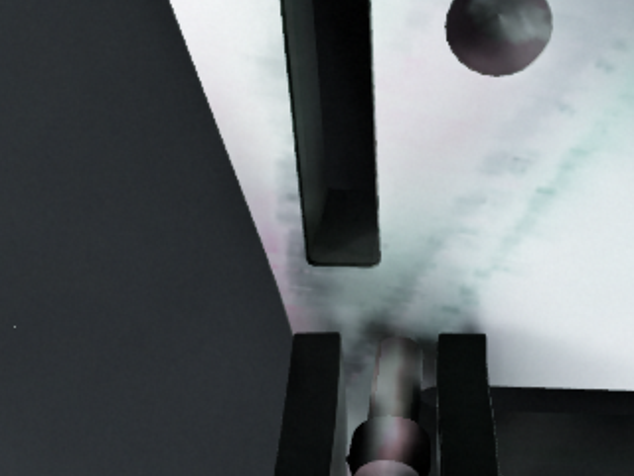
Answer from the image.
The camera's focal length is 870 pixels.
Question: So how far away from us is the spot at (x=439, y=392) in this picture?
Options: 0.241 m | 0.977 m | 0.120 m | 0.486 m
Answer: 0.120 m

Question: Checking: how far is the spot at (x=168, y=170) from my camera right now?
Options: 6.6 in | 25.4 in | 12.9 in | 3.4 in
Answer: 6.6 in

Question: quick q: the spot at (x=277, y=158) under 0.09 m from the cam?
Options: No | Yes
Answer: No

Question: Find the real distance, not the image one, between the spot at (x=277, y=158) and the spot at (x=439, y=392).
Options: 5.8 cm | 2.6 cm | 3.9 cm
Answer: 3.9 cm

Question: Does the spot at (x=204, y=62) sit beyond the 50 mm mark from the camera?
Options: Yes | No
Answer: Yes

